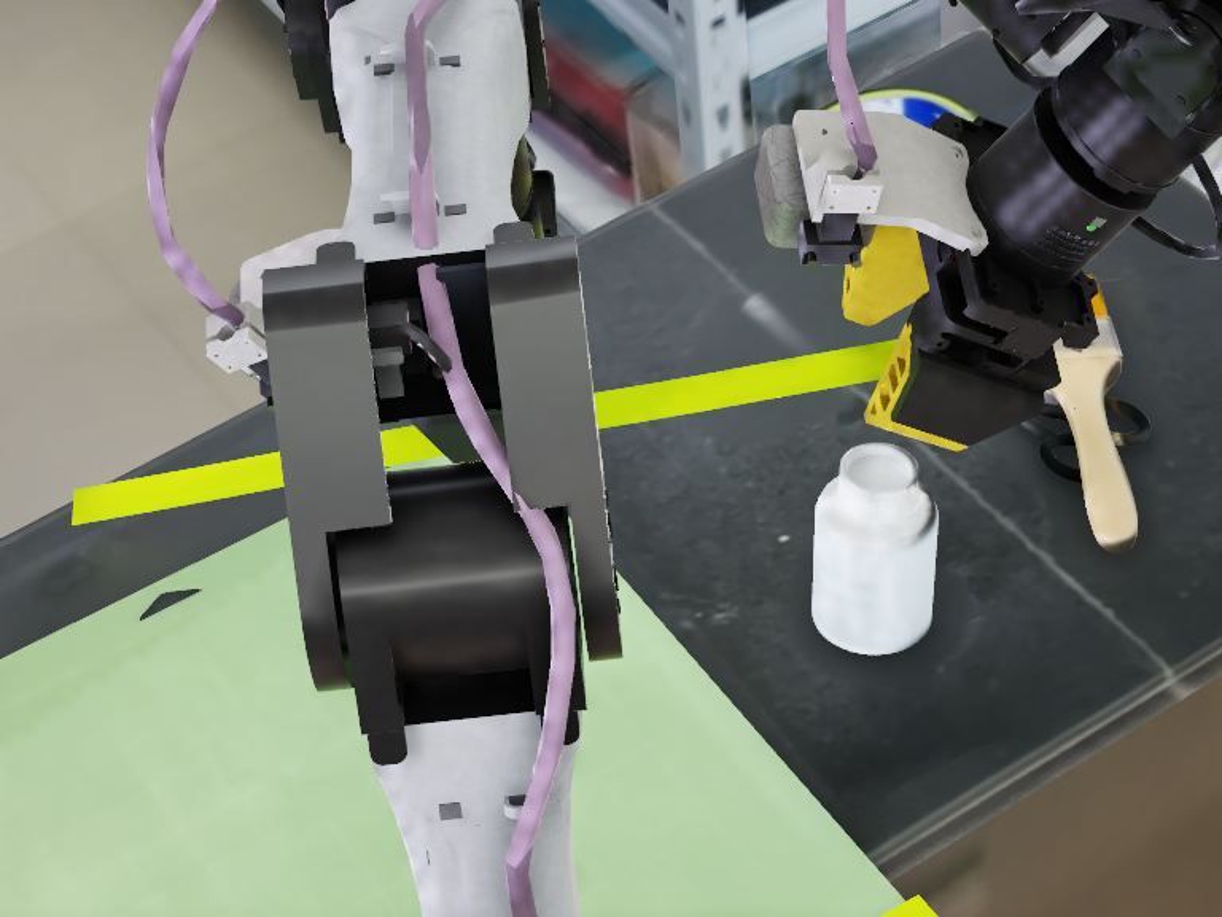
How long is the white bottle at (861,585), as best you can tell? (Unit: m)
0.09

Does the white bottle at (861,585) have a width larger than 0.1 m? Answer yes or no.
No.

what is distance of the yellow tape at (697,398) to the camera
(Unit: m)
1.37

